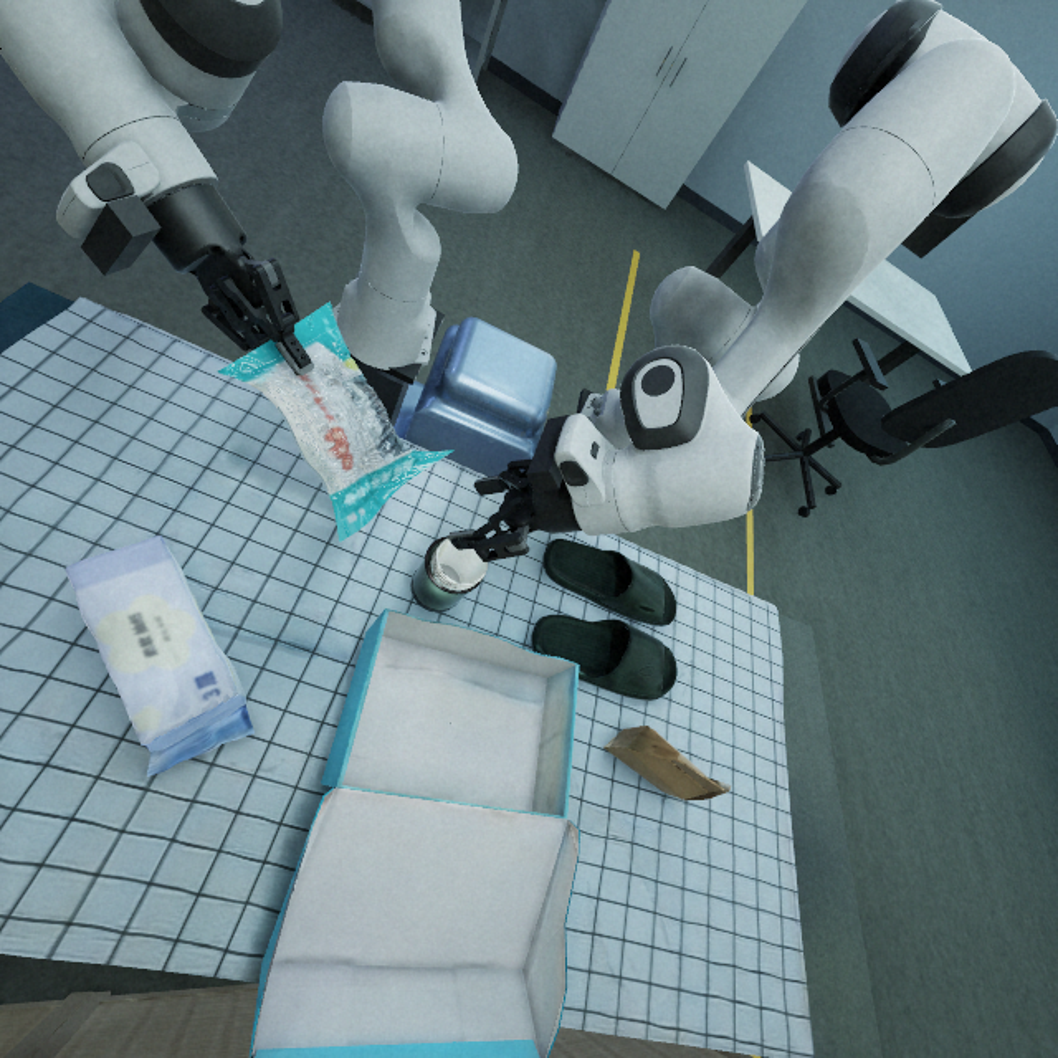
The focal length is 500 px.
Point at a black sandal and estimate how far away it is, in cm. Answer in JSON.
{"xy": [635, 663], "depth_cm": 79.6}
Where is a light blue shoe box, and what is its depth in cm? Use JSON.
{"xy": [430, 868], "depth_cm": 55.5}
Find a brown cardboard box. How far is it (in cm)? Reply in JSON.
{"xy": [652, 761], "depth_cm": 70.7}
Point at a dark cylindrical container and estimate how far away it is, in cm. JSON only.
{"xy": [424, 595], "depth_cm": 71.6}
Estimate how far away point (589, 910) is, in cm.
66.1
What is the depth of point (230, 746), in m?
0.575
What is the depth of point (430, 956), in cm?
55.9
